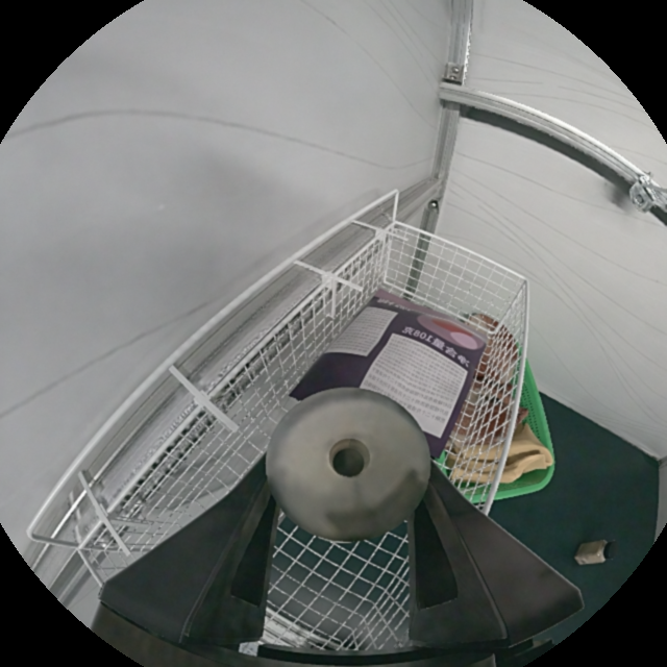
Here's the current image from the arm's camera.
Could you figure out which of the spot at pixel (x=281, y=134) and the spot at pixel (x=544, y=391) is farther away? My answer is the spot at pixel (x=544, y=391).
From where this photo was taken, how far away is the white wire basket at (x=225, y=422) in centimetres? Close to 11.1 centimeters.
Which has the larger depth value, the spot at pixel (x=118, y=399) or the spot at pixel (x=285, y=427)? The spot at pixel (x=118, y=399) is deeper.
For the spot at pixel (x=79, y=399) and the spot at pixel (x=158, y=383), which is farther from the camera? The spot at pixel (x=158, y=383) lies farther out.
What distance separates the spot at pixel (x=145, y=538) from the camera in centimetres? 14.1 centimeters from the camera.
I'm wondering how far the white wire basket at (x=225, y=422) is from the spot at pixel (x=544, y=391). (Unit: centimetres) ~80.1 centimeters
